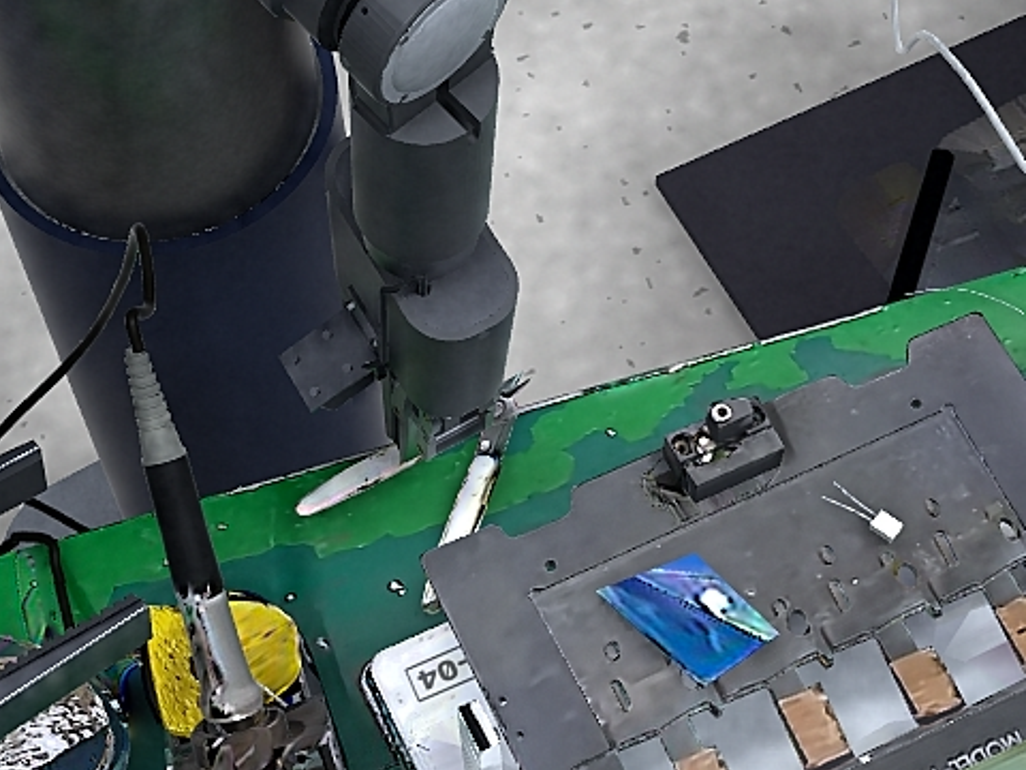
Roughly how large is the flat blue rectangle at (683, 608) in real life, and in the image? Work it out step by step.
True span: about 4.9 cm
Opposite edges: (645, 572), (740, 662)
Apparent span = sqrt((740 - 645)^2 + (662 - 572)^2) = 131 px
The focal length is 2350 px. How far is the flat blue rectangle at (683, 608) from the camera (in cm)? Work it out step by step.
Depth = focal length * true span / apparent span = 2350 * 4.9 / 131 = 87.9 cm
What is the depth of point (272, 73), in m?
1.053
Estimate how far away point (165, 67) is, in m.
0.997
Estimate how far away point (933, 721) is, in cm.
86.2
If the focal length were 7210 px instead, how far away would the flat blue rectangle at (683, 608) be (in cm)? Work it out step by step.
Depth = focal length * true span / apparent span = 7210 * 4.9 / 131 = 269.7 cm
